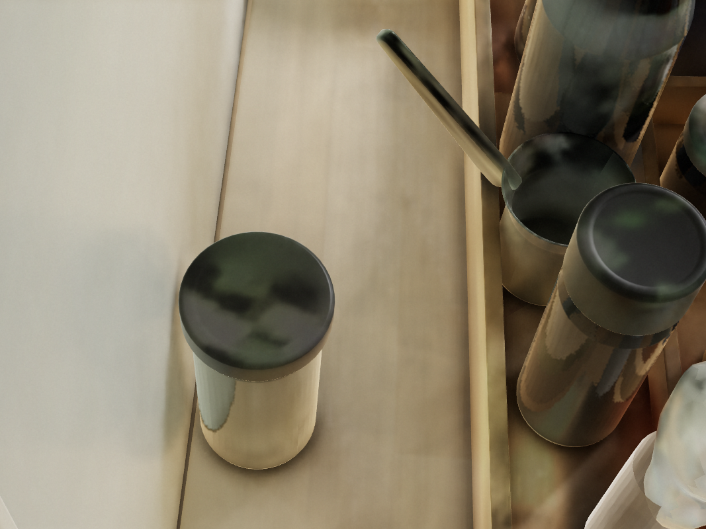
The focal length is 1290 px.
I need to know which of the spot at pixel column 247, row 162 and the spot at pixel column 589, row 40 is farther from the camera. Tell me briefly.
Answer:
My answer is the spot at pixel column 247, row 162.
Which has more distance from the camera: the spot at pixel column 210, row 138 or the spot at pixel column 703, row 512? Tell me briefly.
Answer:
The farther one is the spot at pixel column 210, row 138.
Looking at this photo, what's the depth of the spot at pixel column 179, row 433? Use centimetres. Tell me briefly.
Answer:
It's about 47.7 centimeters away.
